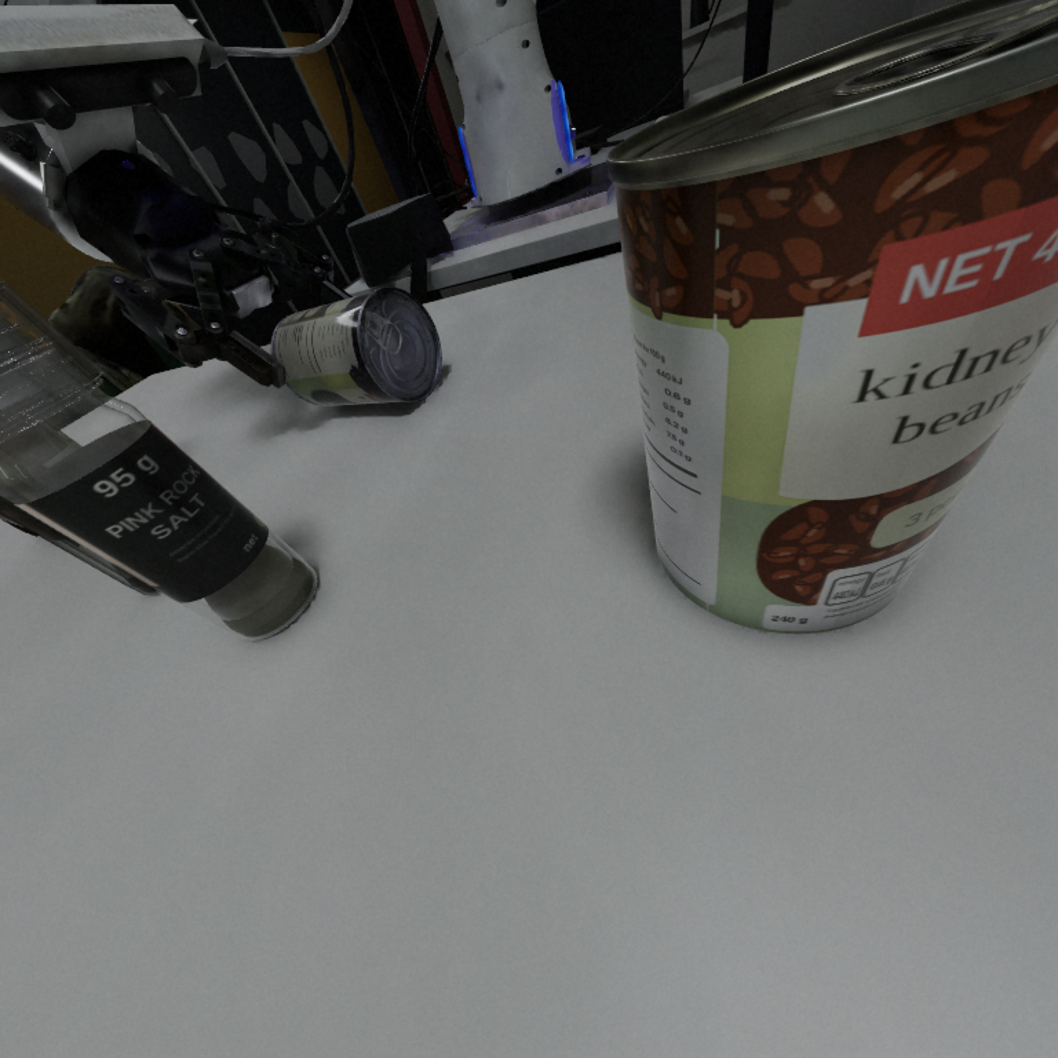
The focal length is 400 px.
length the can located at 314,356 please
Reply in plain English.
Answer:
From one end to the other, the can located at 314,356 is roughly 5 inches.
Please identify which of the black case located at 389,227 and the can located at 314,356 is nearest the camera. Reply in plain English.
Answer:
Between the can located at 314,356 and the black case located at 389,227, the nearer to the camera turns out to be the can.
